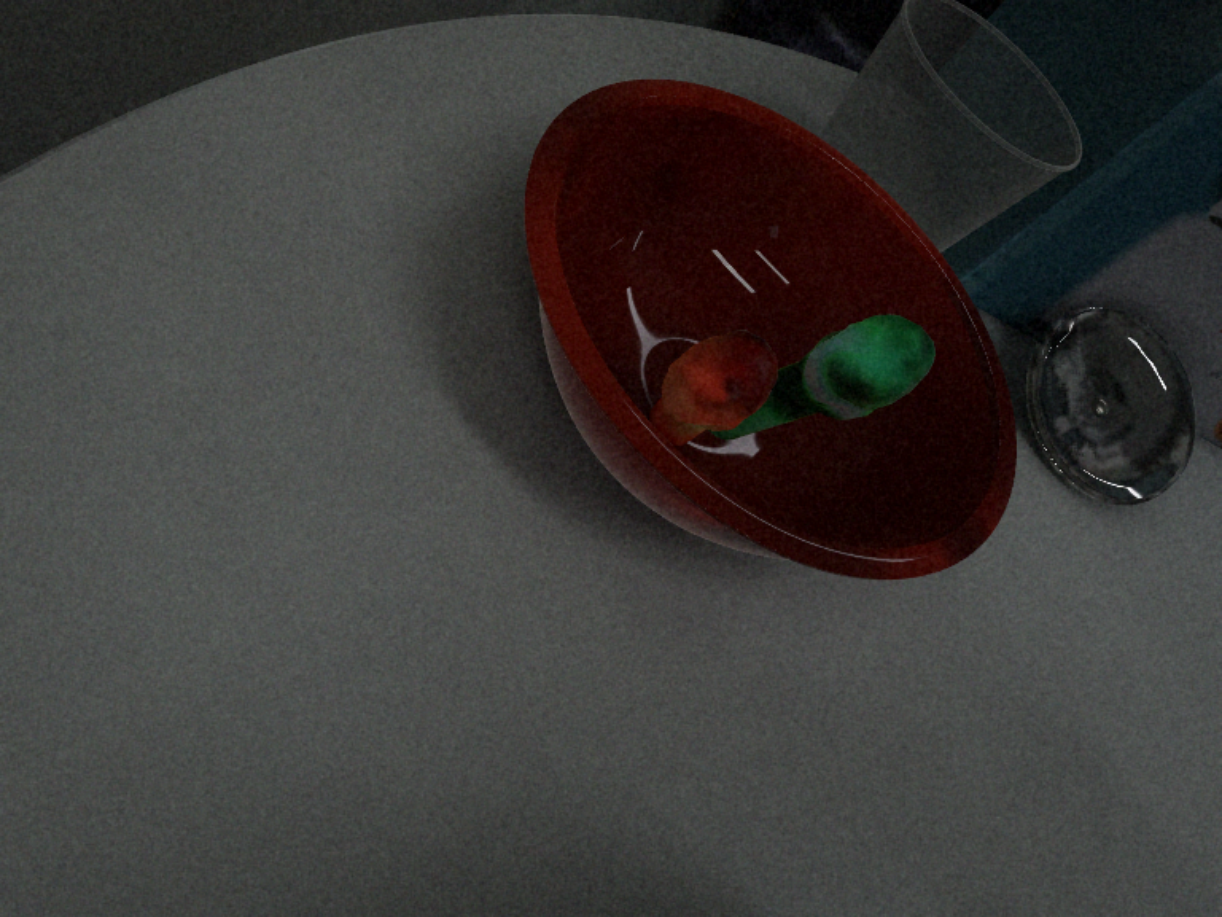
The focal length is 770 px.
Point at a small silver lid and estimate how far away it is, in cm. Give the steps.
Location: (1087, 374)
Edge pixels: (1066, 315), (1156, 496)
Apparent span = √((1156 − 1066)² + (496 − 315)²) = 202 px
Actual span ≈ 9.2 cm
Distance from the camera = focal length × actual span / apparent span = 770 × 9.2 / 202 = 35.1 cm
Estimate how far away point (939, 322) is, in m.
0.258
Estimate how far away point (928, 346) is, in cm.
19.7
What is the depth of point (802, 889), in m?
0.198
